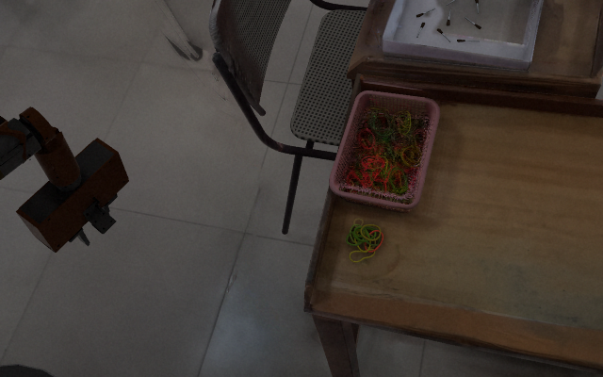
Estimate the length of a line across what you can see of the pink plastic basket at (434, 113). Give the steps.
Physical size: about 15.9 cm
Opposite edges: (342, 139), (429, 159)
Apparent size = sqrt((429 - 342)^2 + (159 - 139)^2) = 89 px
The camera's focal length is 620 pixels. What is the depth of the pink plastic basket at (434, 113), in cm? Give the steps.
Distance = focal length * physical size / apparent size = 620 * 15.9 / 89 = 110.8 cm
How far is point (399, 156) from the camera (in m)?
1.14
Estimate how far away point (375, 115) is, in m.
1.19
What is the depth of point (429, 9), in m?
1.31
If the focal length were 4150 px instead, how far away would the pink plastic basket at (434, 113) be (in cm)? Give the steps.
Distance = focal length * physical size / apparent size = 4150 * 15.9 / 89 = 741.4 cm
